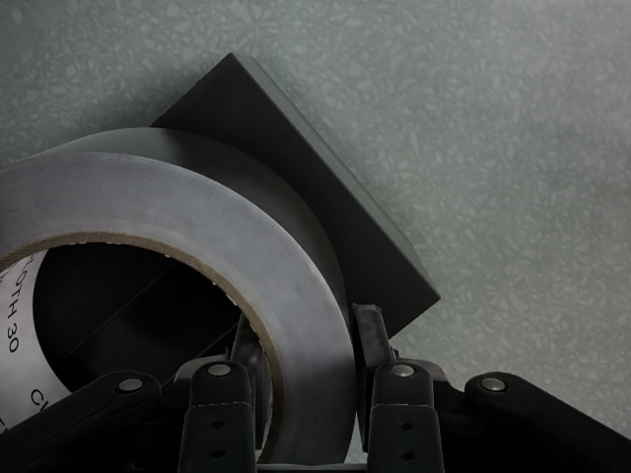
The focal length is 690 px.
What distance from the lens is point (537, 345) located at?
0.30m

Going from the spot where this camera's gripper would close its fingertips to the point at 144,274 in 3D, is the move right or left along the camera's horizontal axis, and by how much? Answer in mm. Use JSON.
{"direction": "left", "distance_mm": 53}

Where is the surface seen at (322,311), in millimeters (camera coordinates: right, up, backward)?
(2, -17, -157)

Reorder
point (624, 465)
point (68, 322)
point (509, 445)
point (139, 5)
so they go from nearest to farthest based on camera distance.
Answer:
point (624, 465)
point (509, 445)
point (68, 322)
point (139, 5)

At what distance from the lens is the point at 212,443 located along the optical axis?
110 mm

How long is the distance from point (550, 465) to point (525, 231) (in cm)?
18.0

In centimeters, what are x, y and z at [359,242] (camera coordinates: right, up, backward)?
(1.4, -0.2, -21.4)

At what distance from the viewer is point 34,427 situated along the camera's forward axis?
0.405ft

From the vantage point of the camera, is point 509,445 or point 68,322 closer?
point 509,445

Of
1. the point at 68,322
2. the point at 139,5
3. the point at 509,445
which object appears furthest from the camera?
the point at 139,5

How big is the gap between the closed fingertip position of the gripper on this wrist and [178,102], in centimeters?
8.1

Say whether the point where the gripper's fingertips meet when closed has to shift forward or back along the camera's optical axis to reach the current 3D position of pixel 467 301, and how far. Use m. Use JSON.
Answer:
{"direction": "forward", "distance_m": 0.107}

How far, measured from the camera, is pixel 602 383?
308 mm

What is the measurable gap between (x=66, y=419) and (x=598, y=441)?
95 millimetres

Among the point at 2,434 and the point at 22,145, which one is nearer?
the point at 2,434

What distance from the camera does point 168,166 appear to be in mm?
148

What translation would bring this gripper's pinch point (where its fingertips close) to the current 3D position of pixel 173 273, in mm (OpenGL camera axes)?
(-44, 18, -24)

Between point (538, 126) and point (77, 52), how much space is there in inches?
7.42

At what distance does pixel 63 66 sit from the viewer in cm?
27.4

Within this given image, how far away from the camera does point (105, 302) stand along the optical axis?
219 mm

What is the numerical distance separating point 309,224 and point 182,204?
4.2 centimetres

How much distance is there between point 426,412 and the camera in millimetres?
120

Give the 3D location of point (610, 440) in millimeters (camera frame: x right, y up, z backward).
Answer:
(51, -35, -119)

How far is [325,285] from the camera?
0.15 meters

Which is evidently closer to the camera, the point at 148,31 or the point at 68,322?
the point at 68,322

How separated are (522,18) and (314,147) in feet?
0.38

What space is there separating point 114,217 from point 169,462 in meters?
0.05
